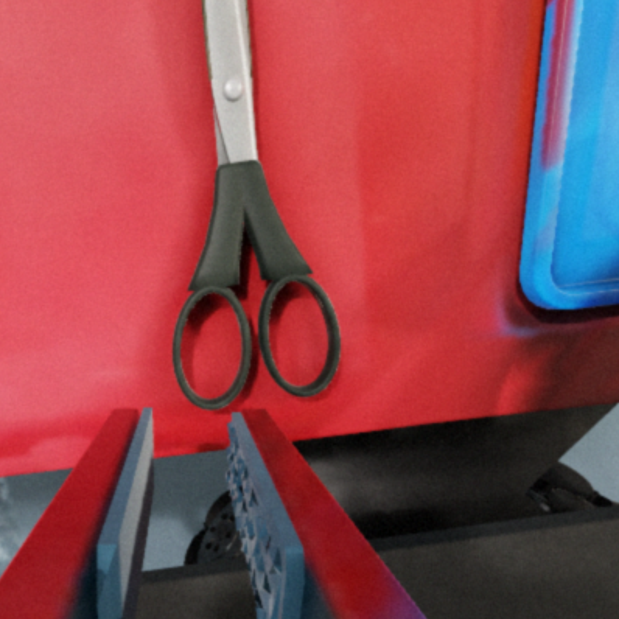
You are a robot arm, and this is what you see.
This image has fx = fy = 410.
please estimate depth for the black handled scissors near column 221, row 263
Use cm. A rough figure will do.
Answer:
12 centimetres
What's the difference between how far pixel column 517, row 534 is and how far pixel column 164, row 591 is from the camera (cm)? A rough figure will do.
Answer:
5 centimetres
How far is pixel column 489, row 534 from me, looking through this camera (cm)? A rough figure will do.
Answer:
20 centimetres
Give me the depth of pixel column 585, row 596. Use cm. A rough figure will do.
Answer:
22 centimetres
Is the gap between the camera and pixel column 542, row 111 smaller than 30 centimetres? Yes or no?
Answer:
yes
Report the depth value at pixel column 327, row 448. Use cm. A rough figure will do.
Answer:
34 centimetres
